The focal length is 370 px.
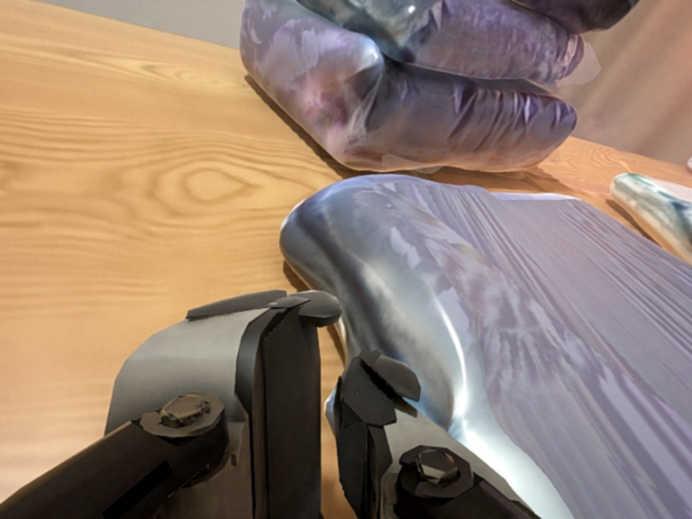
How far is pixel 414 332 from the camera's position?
0.12 m

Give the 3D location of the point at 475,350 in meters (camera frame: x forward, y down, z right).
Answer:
(0.114, 0.028, 0.040)

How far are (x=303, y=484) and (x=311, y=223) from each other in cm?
11.7

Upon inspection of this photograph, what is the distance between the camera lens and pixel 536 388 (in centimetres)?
11.8

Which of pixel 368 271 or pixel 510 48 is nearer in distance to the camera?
pixel 368 271

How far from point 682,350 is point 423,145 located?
0.724 ft

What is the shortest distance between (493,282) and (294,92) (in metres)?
0.25

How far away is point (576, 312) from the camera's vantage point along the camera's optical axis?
0.16 m

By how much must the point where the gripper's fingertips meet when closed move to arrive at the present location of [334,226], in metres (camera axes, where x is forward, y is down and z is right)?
(0.064, -0.047, -0.002)

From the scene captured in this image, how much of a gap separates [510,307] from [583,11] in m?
0.31

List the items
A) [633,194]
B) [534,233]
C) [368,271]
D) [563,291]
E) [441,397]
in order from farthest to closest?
[633,194] > [534,233] > [563,291] > [368,271] > [441,397]

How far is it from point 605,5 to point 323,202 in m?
0.34

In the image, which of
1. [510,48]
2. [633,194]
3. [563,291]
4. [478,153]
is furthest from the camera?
[633,194]

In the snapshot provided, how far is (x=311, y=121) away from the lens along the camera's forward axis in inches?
12.08

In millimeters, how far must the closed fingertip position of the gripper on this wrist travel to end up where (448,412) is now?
37

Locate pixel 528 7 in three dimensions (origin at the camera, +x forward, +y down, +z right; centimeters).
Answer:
(29.5, -20.1, 14.6)

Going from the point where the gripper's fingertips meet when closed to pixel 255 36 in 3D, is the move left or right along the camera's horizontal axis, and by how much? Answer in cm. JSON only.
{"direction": "left", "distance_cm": 8.2}

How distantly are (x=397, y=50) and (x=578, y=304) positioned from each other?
181 millimetres

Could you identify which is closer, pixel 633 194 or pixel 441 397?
pixel 441 397

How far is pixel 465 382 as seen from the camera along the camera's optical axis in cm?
10.8

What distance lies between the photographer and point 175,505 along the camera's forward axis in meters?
0.04

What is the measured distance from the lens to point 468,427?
0.10 metres

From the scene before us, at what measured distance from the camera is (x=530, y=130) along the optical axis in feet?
1.19

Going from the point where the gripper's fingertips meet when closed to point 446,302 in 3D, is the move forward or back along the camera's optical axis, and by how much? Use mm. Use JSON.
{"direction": "forward", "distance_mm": 26}

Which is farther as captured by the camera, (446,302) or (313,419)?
(446,302)

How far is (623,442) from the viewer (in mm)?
114

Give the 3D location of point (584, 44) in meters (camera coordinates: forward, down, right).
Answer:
(0.365, -0.213, 0.236)
